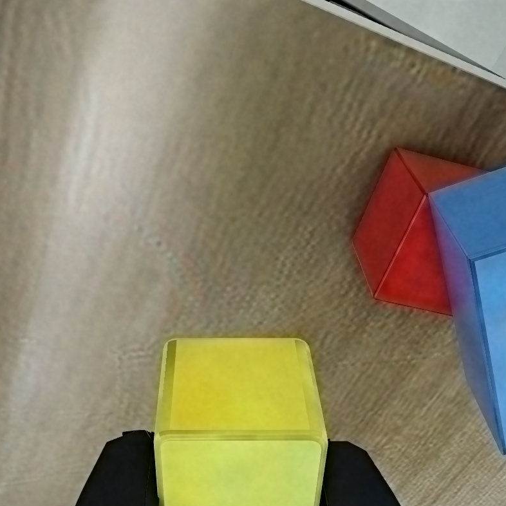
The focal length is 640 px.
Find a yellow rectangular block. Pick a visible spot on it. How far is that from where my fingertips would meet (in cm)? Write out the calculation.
Where the fingertips would meet: pixel (235, 472), depth ~ 13.8 cm
Yellow rectangular block: pixel (242, 494), depth ~ 11.4 cm
Forward = object depth - fingertip depth = 11.4 - 13.8 = -2.4 cm
Right of the fingertips ~ 0.1 cm
Down from the fingertips ~ -0.1 cm
Distance = sqrt(forward**2 + right**2 + down**2) = sqrt((-2.4)**2 + 0.1**2 + (-0.1)**2) = 2.4 cm
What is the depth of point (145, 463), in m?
0.12
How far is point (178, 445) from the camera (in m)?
0.11
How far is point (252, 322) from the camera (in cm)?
20.8
